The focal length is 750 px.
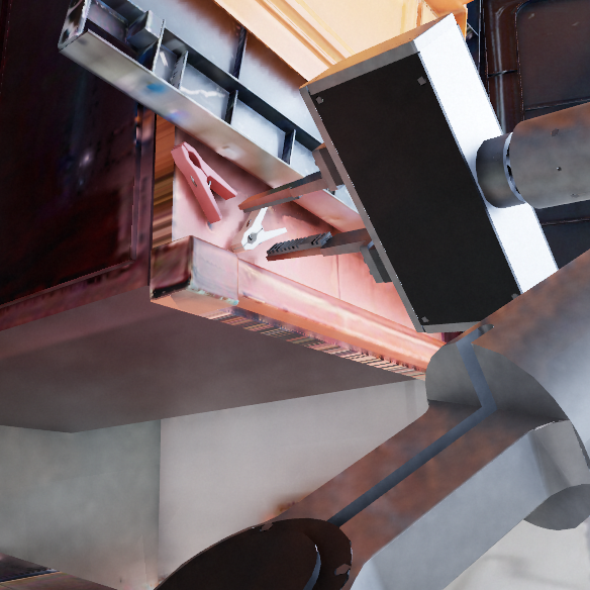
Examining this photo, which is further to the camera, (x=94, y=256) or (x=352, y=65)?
(x=94, y=256)

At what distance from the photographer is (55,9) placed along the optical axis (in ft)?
2.030

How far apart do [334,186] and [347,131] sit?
0.129ft

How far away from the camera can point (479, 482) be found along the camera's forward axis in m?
0.182

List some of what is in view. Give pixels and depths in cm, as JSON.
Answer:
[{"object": "white clothes peg", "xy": [240, 243], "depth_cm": 50.1}, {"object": "pink clothes peg", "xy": [197, 175], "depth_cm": 47.9}]

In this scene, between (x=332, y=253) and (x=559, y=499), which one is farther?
(x=332, y=253)

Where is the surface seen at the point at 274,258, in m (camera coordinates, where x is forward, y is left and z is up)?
(0.515, 0.014, 0.025)

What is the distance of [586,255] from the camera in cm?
23.7

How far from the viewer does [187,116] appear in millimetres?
471

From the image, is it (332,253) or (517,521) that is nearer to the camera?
(517,521)

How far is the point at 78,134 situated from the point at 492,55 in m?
0.485

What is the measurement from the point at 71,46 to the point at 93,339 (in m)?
0.253

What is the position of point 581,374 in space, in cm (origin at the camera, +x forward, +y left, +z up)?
(19.3, -7.3, -2.0)

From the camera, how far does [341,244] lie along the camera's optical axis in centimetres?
46.4

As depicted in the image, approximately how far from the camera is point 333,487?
0.677 ft

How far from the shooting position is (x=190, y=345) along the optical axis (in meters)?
0.621

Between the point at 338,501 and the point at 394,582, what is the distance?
32 mm

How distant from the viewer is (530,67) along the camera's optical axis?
805 millimetres
